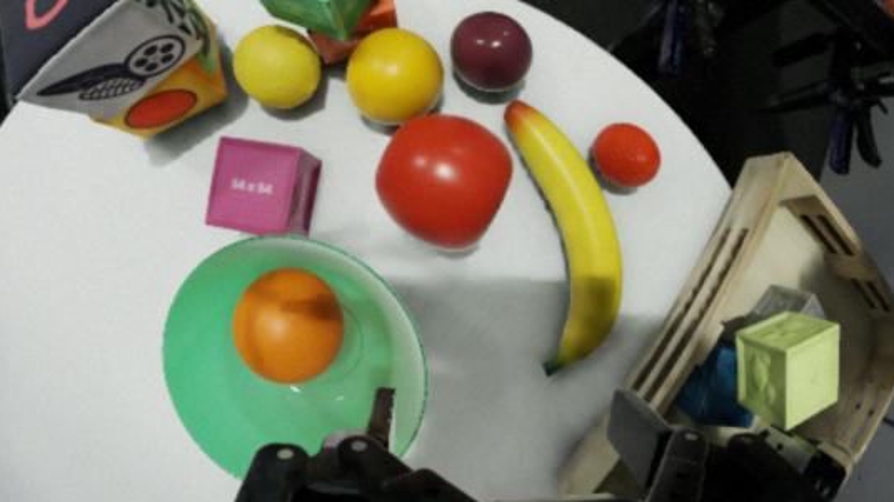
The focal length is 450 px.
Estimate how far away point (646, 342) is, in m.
0.306
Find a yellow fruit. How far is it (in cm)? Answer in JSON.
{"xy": [414, 69], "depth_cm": 23.0}
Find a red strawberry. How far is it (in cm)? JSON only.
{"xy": [629, 142], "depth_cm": 24.4}
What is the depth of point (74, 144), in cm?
28.7
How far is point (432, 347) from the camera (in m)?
0.308
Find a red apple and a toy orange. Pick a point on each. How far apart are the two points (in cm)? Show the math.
Red apple: pixel (432, 184), depth ≈ 21.9 cm
Toy orange: pixel (306, 332), depth ≈ 23.9 cm
Gap across the image ≈ 10.3 cm
Depth gap = 23.9 - 21.9 = 2.0 cm
Straight-line distance = sqrt(gap across the image^2 + depth gap^2) = sqrt(10.3^2 + 2.0^2) = 10.5 cm
